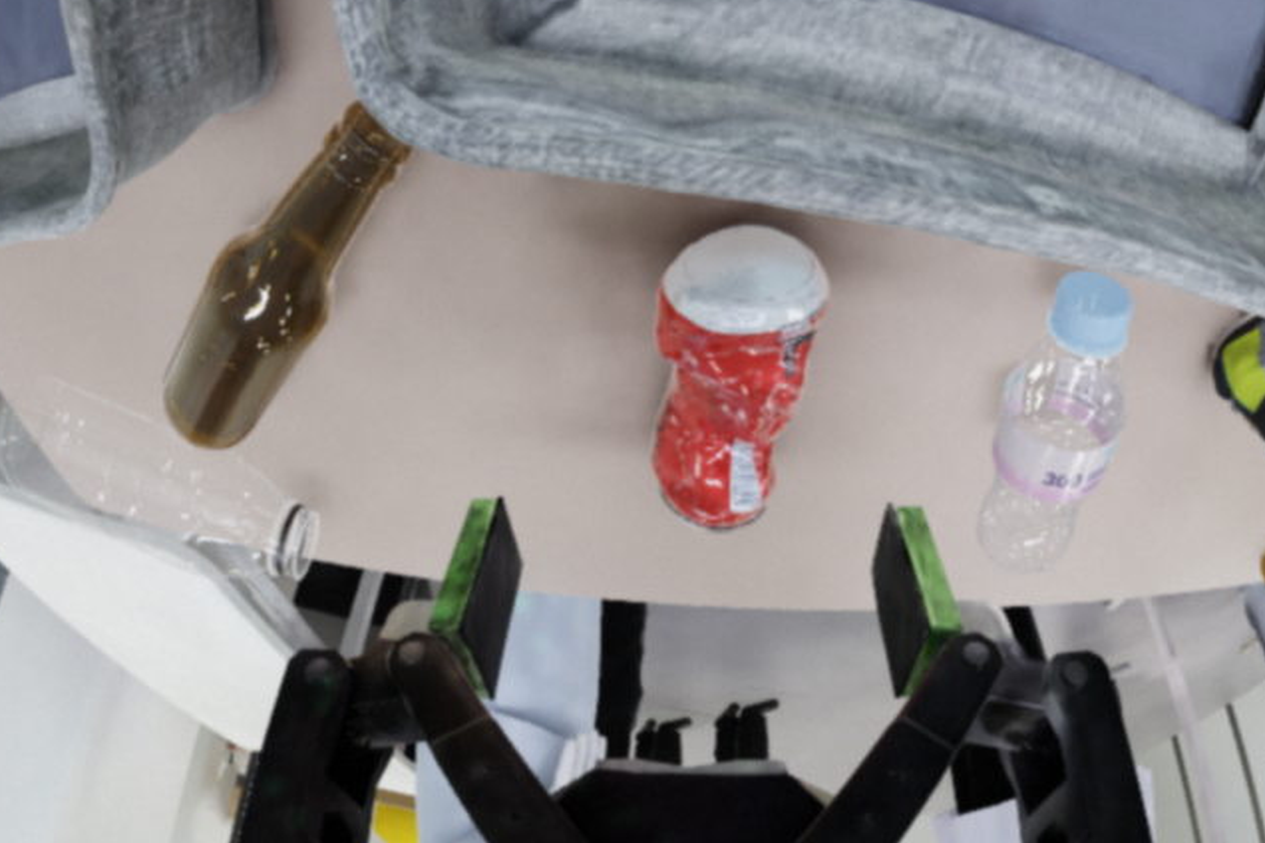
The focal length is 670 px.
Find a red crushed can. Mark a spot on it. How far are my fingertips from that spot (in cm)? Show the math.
Where the fingertips would meet: at (696, 500), depth ≈ 15.9 cm
Red crushed can: at (754, 279), depth ≈ 19.8 cm
Forward = object depth - fingertip depth = 19.8 - 15.9 = 3.9 cm
Right of the fingertips ≈ 1.7 cm
Down from the fingertips ≈ -6.0 cm
Distance = √(forward² + right² + down²) = √(3.9² + 1.7² + (-6.0)²) = 7.4 cm
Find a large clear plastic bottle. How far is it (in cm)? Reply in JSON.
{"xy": [174, 496], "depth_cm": 27.0}
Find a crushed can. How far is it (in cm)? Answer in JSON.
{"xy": [1262, 376], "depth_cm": 23.1}
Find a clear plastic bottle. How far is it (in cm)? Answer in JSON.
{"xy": [1017, 531], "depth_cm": 29.1}
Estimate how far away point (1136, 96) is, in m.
0.168
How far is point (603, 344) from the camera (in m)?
0.270
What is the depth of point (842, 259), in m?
0.239
